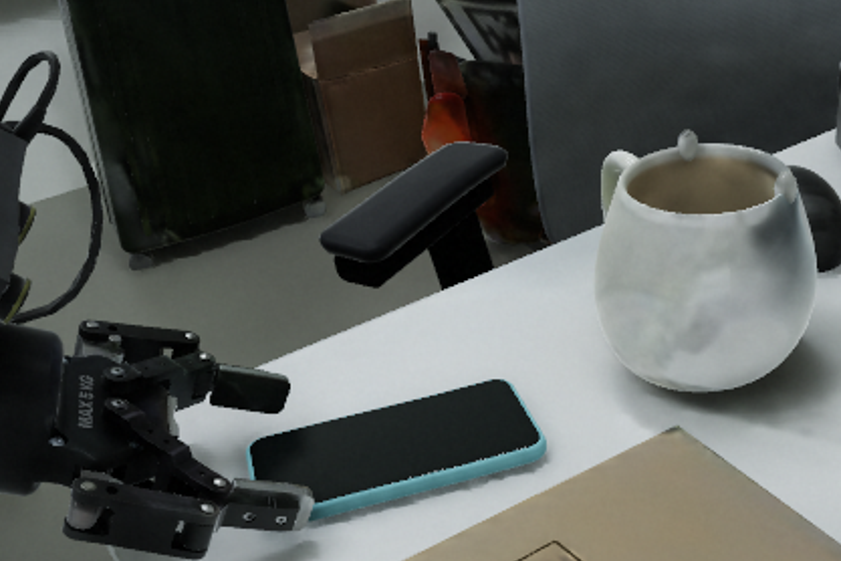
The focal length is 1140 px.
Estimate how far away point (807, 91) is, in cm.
121.9
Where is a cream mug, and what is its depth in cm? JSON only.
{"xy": [674, 257], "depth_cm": 54.2}
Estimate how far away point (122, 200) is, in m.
2.36
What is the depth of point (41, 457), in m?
0.48
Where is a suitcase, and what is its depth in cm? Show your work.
Position in the image: (186, 83)
Edge pixels: (80, 102), (298, 54)
Apparent size = sqrt((298 - 80)**2 + (102 - 54)**2) = 223 px
Actual size ~ 45.3 cm
Distance from the camera = focal length * actual size / apparent size = 1140 * 45.3 / 223 = 231.6 cm
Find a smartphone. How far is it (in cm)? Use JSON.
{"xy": [341, 477], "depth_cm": 54.8}
